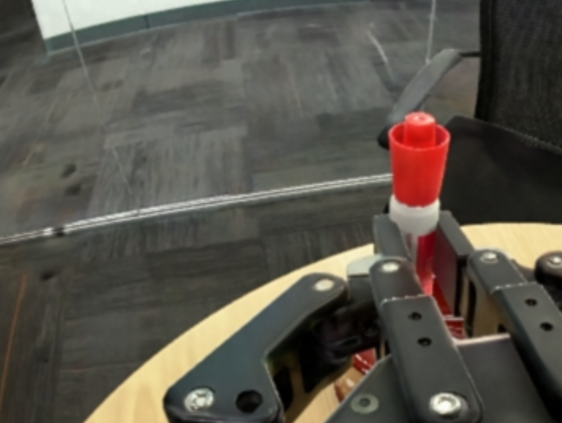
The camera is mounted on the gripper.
Prompt: The surface at x=296, y=379 is how far from the camera? Reply in plain English.
Response: Seen from the camera, the surface at x=296, y=379 lies at a depth of 10.9 centimetres.

Prompt: Figure out the depth difference between the surface at x=281, y=194 and the closer surface at x=304, y=282
Reply in plain English.
Response: How much farther the surface at x=281, y=194 is than the surface at x=304, y=282 from the camera: 145.2 centimetres.

Prompt: Estimate the camera's range to the surface at x=529, y=281. Reply in plain English.
Response: The camera is separated from the surface at x=529, y=281 by 11.8 centimetres.

Prompt: Ranking the surface at x=488, y=118 and the surface at x=216, y=308 by distance from the camera, which comes out farther? Reply in plain English.
Response: For the surface at x=488, y=118 versus the surface at x=216, y=308, the deeper object is the surface at x=216, y=308.

Prompt: Between the surface at x=304, y=282 and the surface at x=296, y=379, what's the distance? Reply in plain English.
Response: The surface at x=304, y=282 and the surface at x=296, y=379 are 2.5 centimetres apart.

